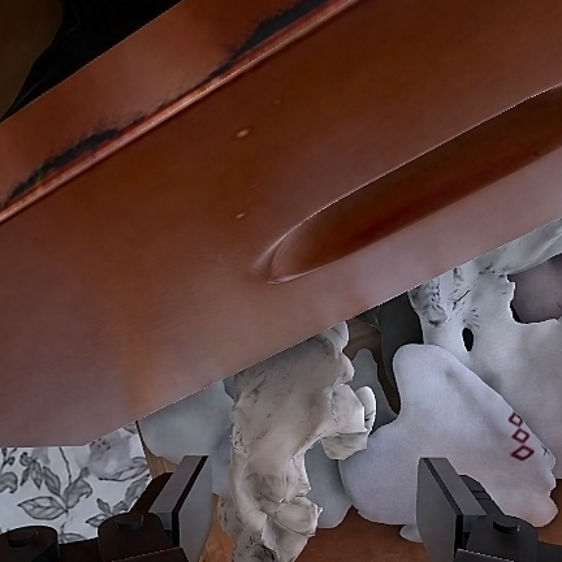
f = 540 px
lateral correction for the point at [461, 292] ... Right 7 centimeters.
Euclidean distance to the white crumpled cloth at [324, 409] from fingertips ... 8 centimeters.
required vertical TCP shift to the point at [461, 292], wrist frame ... Up 5 centimeters.
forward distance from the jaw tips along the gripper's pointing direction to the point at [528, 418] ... 11 centimeters.
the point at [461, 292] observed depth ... 27 centimeters.
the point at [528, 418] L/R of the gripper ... Right.
